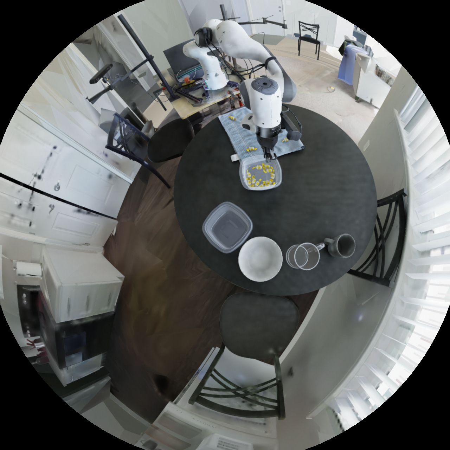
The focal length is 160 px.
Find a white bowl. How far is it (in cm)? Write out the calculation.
Location: (258, 267)
Endpoints: (260, 236), (260, 281)
Size in the image = 281 - 236 = 45 px
True size: about 16.3 cm
Depth = focal length * true size / size in the image = 160 * 16.3 / 45 = 58.0 cm
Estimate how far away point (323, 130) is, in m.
0.692
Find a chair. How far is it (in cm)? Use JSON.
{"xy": [261, 325], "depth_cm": 82.6}
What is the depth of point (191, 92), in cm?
92.5
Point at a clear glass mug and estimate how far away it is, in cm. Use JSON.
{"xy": [299, 256], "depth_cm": 59.4}
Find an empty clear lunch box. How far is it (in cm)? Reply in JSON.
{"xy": [219, 227], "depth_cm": 70.1}
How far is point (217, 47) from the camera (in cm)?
53.4
